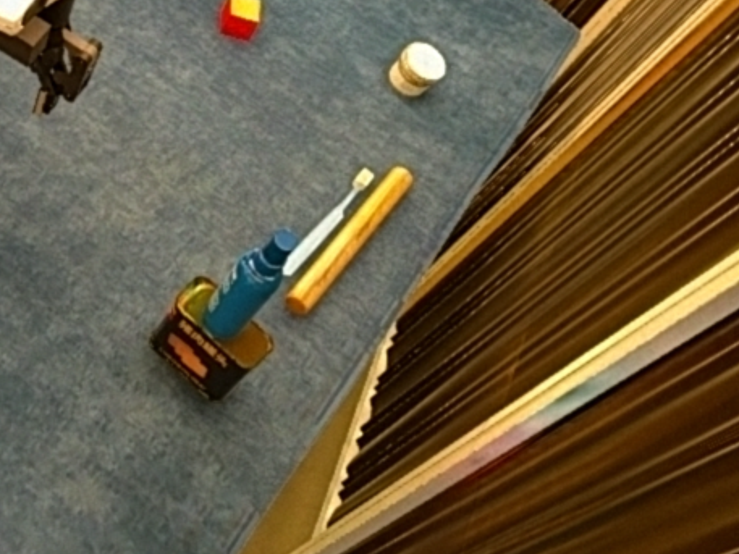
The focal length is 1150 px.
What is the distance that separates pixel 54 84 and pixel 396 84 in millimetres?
544

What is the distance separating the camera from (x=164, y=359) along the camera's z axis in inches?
42.51

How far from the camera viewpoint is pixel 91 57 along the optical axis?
89.8 centimetres

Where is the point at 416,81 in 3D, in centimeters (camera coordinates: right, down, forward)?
(5.5, -23.1, 137.0)

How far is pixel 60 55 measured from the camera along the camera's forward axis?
0.933m

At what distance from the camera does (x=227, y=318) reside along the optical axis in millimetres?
992

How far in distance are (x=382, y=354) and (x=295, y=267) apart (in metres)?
0.759

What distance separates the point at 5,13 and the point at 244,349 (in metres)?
0.380

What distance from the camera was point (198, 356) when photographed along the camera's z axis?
3.438 feet

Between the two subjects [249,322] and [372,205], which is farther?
[372,205]

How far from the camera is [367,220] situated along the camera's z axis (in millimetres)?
1241

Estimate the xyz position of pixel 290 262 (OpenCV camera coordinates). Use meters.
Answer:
(-0.083, -0.015, 1.196)

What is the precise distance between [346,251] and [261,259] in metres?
0.284

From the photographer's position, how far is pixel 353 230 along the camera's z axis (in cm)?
122.6

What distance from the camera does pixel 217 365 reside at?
104.0 cm

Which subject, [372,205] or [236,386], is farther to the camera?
[372,205]

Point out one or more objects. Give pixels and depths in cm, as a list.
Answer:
- wooden rod (351, 239): 121.8 cm
- red cube (238, 16): 128.8 cm
- black tin can (212, 364): 104.3 cm

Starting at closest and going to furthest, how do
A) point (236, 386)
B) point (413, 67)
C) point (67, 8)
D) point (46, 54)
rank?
point (67, 8)
point (46, 54)
point (236, 386)
point (413, 67)
